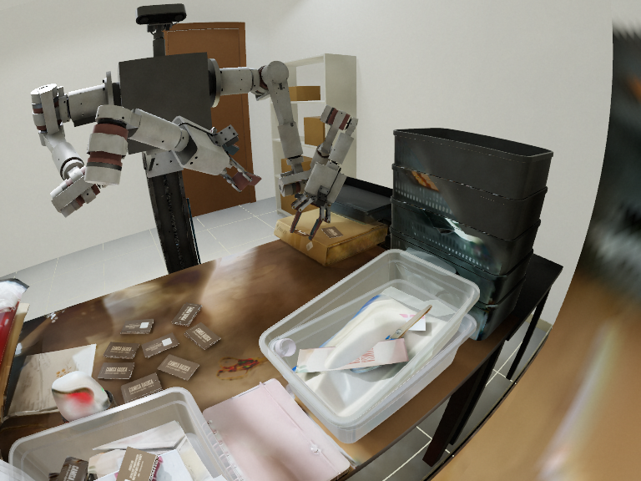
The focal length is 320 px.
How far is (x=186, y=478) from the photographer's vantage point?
1.162 ft

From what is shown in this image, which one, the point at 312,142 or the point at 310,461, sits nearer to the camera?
the point at 310,461

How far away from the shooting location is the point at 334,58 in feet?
7.263

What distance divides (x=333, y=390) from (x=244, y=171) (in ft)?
1.291

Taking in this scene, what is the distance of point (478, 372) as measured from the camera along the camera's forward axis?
75.5cm

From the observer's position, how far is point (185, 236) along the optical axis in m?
1.276

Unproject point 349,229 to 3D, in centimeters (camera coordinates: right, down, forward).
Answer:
(9.9, -3.9, 111.3)

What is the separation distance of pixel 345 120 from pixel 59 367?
3.142 ft

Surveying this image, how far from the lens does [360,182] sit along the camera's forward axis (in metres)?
1.501

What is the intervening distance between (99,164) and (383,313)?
0.521 metres

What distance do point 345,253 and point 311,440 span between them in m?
0.668

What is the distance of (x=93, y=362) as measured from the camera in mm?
604

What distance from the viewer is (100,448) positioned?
1.209ft

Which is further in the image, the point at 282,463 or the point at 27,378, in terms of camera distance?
the point at 27,378

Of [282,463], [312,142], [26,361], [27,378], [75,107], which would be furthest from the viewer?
[312,142]

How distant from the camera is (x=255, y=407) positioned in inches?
20.25

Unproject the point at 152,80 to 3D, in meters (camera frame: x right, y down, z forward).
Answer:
(-0.476, -0.453, 0.756)
